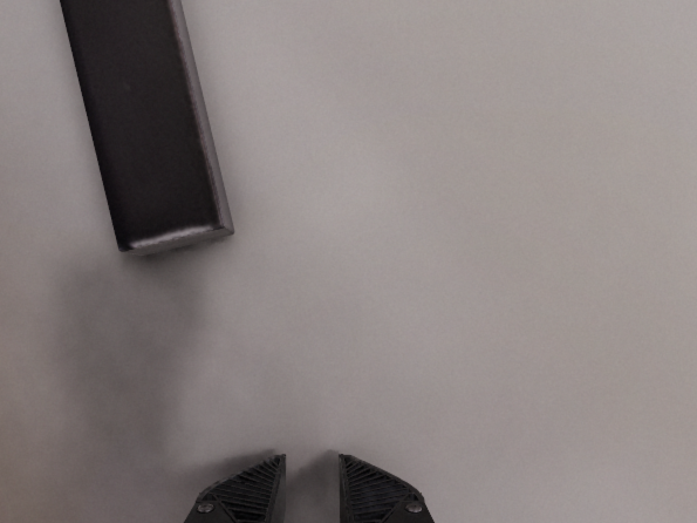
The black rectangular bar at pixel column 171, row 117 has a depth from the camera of 17.3 centimeters.
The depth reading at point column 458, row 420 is 19.5 centimeters.
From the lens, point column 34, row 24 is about 19.5 centimeters away.
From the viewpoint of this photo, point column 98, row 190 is 19.2 centimeters away.
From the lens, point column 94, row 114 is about 17.2 centimeters away.
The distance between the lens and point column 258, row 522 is 12.1 centimeters.
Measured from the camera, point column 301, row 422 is 19.1 centimeters away.
